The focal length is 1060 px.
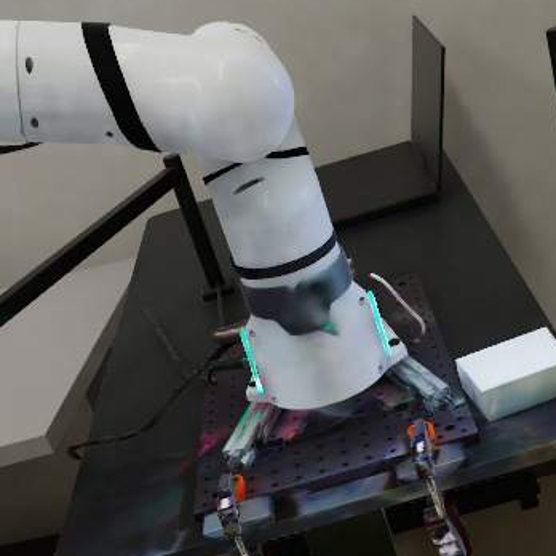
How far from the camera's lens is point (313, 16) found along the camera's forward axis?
2.054 metres

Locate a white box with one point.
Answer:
[526, 379]

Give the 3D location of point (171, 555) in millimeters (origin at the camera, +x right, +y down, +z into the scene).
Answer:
(-107, 278, 1060)

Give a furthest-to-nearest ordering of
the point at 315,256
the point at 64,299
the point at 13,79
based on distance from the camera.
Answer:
the point at 64,299 > the point at 315,256 > the point at 13,79

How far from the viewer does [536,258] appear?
219.3 cm

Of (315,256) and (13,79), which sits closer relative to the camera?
(13,79)

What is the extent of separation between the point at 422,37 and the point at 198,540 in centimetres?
110.5

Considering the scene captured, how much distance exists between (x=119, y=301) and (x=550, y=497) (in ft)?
3.410

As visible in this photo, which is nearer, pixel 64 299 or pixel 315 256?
pixel 315 256

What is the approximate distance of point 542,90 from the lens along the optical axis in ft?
6.746

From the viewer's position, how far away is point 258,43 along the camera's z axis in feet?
3.342

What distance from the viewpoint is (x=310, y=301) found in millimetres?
1104

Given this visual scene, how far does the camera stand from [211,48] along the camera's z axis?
0.989 metres

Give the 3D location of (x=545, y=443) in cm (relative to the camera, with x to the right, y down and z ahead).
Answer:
(26.6, 16.3, 102.8)

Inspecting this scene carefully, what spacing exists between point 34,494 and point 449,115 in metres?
1.330

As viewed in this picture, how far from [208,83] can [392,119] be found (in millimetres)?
1194

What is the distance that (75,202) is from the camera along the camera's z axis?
88.93 inches

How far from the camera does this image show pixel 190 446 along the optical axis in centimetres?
125.1
